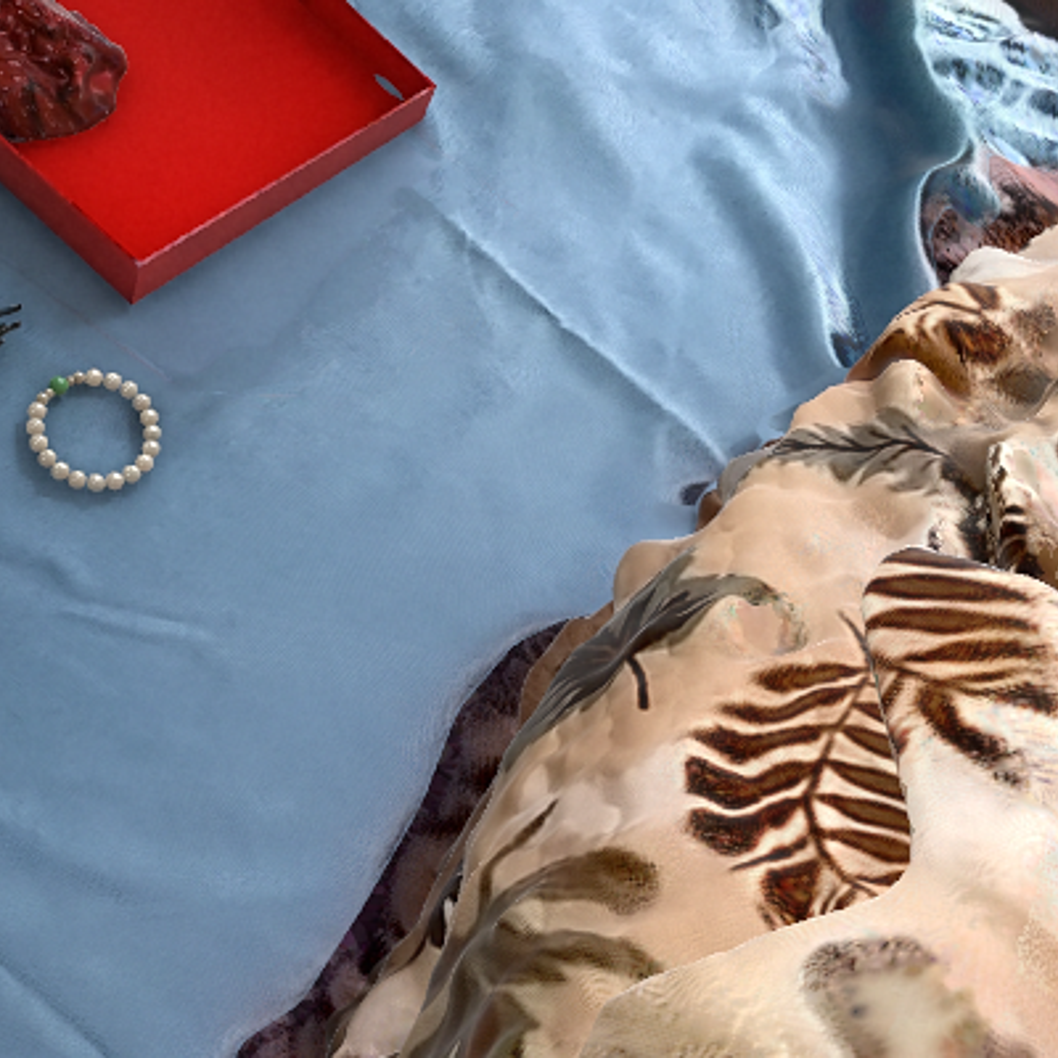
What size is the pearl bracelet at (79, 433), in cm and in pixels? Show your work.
Actual size ≈ 6.7 cm
Edge pixels: (29, 442), (155, 421)
Apparent size = √((155 − 29)² + (442 − 421)²) = 128 px
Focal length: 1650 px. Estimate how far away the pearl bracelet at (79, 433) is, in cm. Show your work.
Depth = focal length × actual size ÷ apparent size = 1650 × 6.7 ÷ 128 = 86.4 cm
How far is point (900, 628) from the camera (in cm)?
53.5
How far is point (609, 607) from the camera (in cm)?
88.4
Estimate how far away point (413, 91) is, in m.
1.02
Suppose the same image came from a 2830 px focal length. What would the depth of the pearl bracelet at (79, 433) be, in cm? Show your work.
Depth = focal length × actual size ÷ apparent size = 2830 × 6.7 ÷ 128 = 148.1 cm
